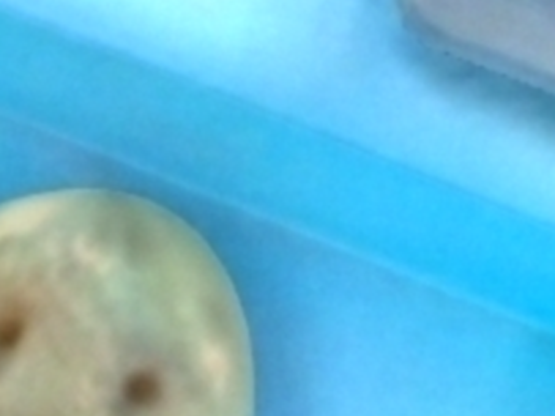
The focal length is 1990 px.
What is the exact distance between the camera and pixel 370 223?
292 millimetres

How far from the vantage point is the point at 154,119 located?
28.2 cm

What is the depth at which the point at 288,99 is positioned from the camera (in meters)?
0.26

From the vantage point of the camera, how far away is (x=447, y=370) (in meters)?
0.32

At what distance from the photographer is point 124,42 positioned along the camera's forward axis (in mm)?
259

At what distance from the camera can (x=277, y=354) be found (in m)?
0.31

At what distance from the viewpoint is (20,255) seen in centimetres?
27.9

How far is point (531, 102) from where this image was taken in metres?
0.26

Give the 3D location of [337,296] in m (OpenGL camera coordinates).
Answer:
(0.009, -0.014, -0.315)

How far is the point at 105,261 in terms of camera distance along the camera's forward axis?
0.913ft
